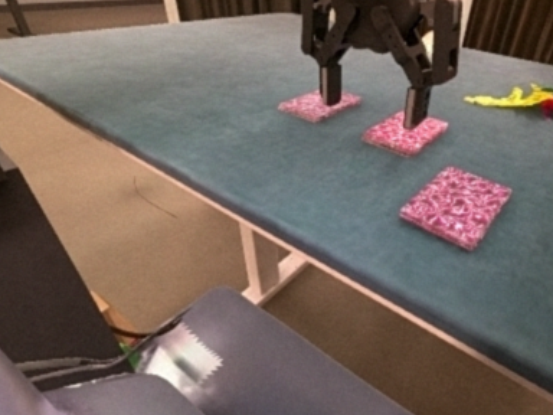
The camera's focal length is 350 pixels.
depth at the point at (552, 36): 32.5 in
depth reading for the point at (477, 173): 11.2 in
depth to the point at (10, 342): 16.0 in
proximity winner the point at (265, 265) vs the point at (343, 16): The point at (343, 16)
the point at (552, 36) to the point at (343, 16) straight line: 38.3 in
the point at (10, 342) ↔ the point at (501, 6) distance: 42.2 in
